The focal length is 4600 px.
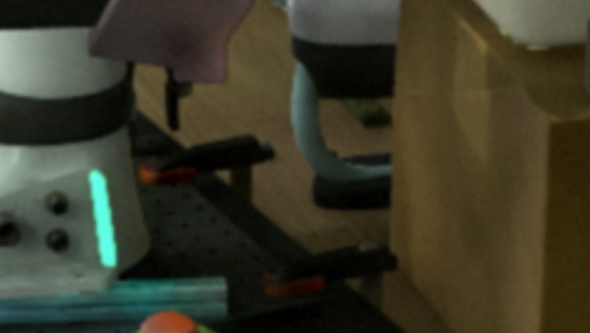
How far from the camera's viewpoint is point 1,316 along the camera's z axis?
11.161 ft

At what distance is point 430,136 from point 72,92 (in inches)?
14.56

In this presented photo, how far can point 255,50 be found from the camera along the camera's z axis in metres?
4.177

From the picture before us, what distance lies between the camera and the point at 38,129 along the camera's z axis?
3.383 meters

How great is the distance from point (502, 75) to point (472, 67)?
0.233ft

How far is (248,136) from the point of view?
3.676m

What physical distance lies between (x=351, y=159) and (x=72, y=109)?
0.562 metres

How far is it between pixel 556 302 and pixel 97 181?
1.154ft

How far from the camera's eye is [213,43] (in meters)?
2.913

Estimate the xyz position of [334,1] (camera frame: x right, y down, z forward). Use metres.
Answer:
(0.032, -0.135, 3.761)

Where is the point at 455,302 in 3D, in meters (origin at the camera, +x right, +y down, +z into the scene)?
(0.126, 0.107, 3.619)

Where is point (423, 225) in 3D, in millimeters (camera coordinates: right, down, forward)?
(103, 47, 3677)

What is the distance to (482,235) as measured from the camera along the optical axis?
3.540 meters

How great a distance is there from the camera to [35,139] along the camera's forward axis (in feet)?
11.109

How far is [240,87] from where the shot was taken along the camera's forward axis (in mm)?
4094

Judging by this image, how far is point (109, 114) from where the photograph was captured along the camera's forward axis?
3.403m
